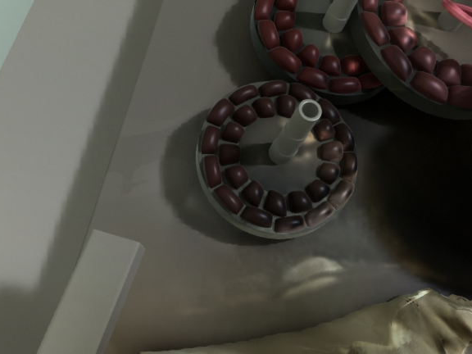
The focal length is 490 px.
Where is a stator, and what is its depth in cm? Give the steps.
Location: (293, 174)
Edge pixels: (230, 92), (321, 226)
Span in pixels = √((321 − 230)² + (226 − 92)²) = 162 px
Physical span ≈ 11.7 cm
Distance = focal length × physical span ÷ span in pixels = 490 × 11.7 ÷ 162 = 35.4 cm
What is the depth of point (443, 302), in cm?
32.2
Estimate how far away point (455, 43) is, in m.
0.39
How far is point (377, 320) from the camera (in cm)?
31.6
